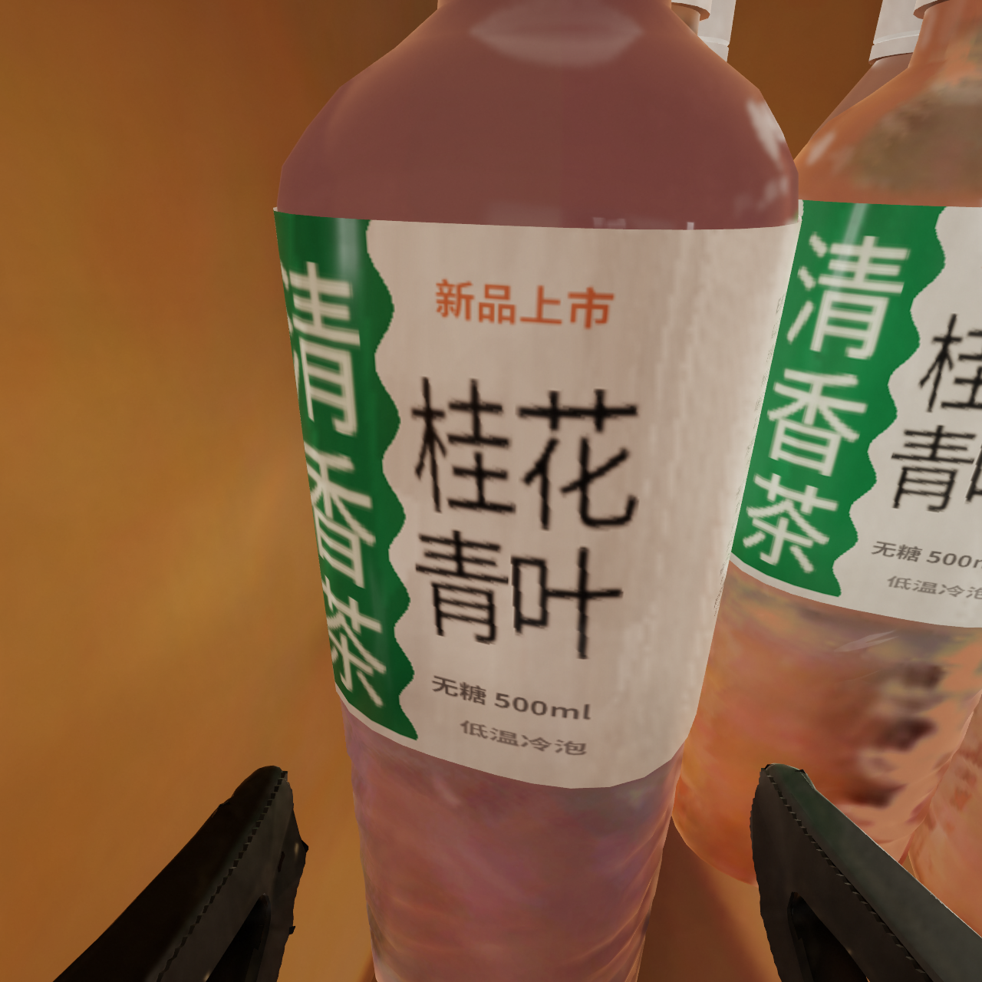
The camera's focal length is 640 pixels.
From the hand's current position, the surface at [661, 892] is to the right.
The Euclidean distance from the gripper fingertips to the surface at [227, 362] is 0.071m.
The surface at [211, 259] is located 0.082m from the end effector's fingertips.
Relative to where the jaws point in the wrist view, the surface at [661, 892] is 0.098m down.
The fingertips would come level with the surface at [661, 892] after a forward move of 0.043m.
